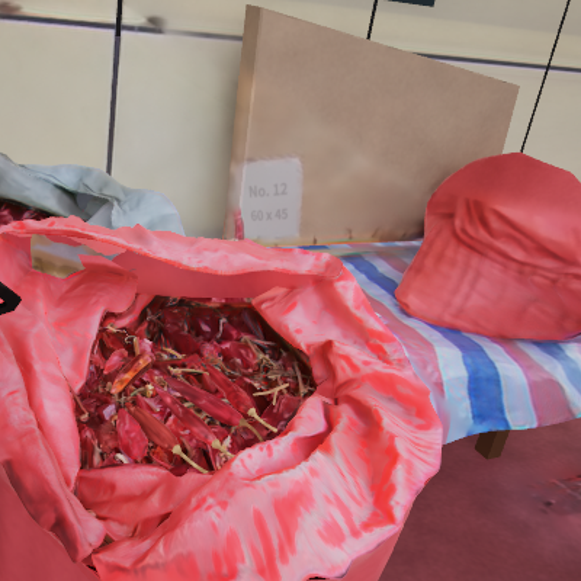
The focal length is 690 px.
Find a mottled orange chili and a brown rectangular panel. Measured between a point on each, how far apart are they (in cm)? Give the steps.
Mottled orange chili: pixel (129, 374), depth ≈ 77.1 cm
Brown rectangular panel: pixel (310, 96), depth ≈ 134.7 cm
Offset in the image plane ≈ 55.8 cm
Depth offset = 134.7 − 77.1 = 57.6 cm
Distance = √(offset in the image plane² + depth offset²) = √(55.8² + 57.6²) = 80.2 cm
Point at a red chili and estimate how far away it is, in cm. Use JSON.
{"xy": [189, 420], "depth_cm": 74.1}
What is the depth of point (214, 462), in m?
0.759
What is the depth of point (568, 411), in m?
1.297
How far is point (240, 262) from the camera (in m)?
0.802
